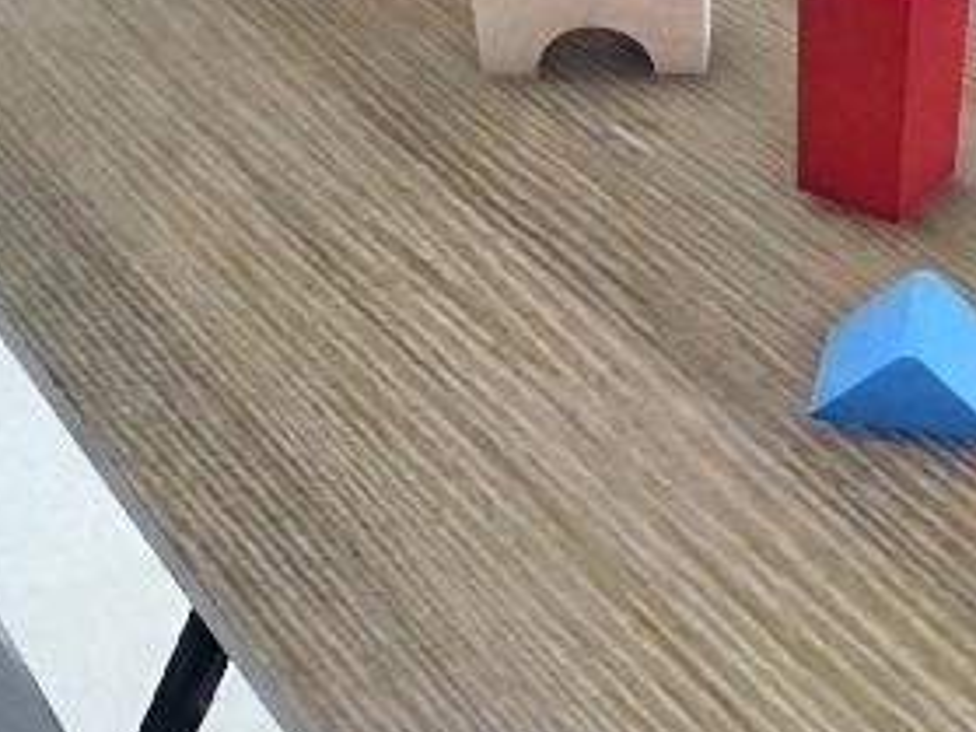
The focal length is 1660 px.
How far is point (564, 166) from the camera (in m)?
0.418
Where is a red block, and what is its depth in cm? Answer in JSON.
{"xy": [858, 106], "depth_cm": 37.6}
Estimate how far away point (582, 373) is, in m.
0.356
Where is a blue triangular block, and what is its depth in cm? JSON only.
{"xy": [904, 348], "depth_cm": 32.6}
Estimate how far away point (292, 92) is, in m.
0.453
